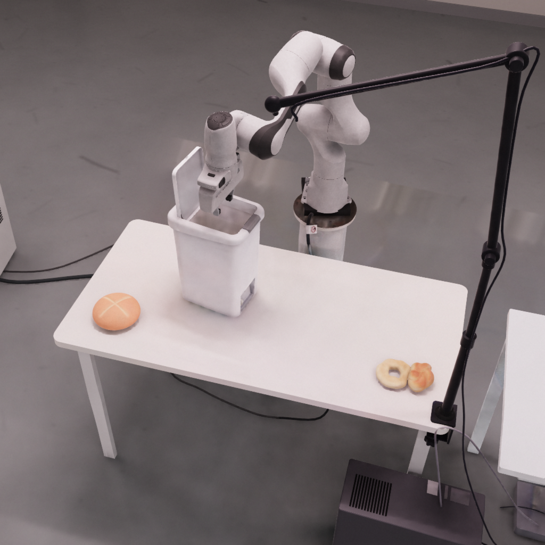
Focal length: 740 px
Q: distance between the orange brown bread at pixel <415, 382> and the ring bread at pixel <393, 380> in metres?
0.06 meters

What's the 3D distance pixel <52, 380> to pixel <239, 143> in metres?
1.57 meters

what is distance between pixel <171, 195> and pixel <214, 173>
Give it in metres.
2.05 meters

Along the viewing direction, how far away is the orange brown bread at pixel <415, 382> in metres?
2.12 meters

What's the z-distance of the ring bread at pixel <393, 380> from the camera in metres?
2.14 meters

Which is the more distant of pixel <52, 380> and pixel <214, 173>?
Pixel <52, 380>

